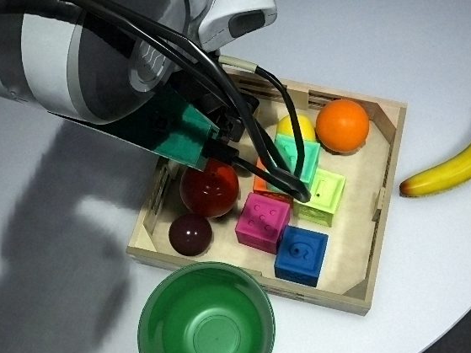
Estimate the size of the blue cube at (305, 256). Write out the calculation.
Real span ≈ 5.5 cm
Edge pixels: (278, 250), (322, 261)
Span in the image = √((322 − 278)² + (261 − 250)²) = 45 px
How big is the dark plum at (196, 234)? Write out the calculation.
Real span ≈ 5.4 cm
Edge pixels: (168, 234), (212, 234)
Span in the image = 212 − 168 = 44 px
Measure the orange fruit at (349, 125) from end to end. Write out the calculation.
Real span ≈ 6.9 cm
Edge pixels: (315, 125), (369, 125)
Span in the image = 369 − 315 = 54 px
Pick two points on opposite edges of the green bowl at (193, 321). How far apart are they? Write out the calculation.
Real span ≈ 15.3 cm
Edge pixels: (137, 332), (275, 332)
Span in the image = 275 − 137 = 138 px
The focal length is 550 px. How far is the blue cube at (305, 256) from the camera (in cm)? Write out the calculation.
Depth = focal length × real span / span in the image = 550 × 5.5 / 45 = 67.2 cm
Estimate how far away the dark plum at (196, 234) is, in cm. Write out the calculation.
Depth = focal length × real span / span in the image = 550 × 5.4 / 44 = 67.5 cm
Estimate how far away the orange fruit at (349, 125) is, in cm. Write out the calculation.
Depth = focal length × real span / span in the image = 550 × 6.9 / 54 = 70.3 cm
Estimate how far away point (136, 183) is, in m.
0.753
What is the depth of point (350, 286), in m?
0.691
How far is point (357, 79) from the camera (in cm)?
80.5
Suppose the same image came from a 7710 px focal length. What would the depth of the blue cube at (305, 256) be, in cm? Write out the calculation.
Depth = focal length × real span / span in the image = 7710 × 5.5 / 45 = 942.3 cm
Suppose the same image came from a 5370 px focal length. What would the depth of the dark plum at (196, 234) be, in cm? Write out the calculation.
Depth = focal length × real span / span in the image = 5370 × 5.4 / 44 = 659.0 cm
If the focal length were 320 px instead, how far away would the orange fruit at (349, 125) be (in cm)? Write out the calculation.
Depth = focal length × real span / span in the image = 320 × 6.9 / 54 = 40.9 cm
